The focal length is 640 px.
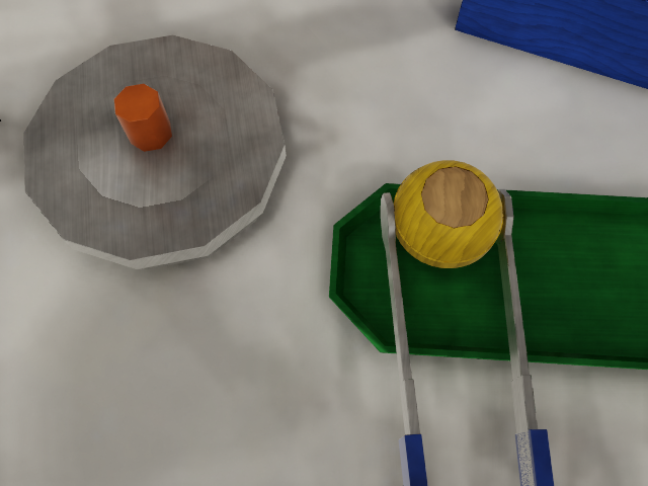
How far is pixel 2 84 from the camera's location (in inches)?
11.44

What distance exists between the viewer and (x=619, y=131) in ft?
0.915

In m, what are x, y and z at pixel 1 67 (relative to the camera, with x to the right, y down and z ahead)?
(-0.149, -0.081, 0.294)

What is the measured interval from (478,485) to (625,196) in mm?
127

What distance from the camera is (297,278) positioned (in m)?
0.252

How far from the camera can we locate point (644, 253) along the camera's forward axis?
25.1 cm

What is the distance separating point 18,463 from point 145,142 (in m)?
0.124

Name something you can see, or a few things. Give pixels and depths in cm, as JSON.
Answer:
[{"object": "yellow rounded toy food", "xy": [437, 220], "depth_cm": 19.6}, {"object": "lid", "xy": [118, 183], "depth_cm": 24.2}]

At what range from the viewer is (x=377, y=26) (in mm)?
303

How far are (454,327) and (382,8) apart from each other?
0.529 feet

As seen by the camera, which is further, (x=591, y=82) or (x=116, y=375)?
(x=591, y=82)

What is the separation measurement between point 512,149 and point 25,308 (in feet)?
0.690

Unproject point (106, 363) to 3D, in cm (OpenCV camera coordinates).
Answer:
(-8.2, 4.5, 23.9)

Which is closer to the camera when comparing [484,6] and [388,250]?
[388,250]

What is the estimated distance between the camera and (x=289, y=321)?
0.805ft

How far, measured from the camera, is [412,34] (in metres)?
0.301

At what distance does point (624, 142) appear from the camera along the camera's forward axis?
27.7 cm
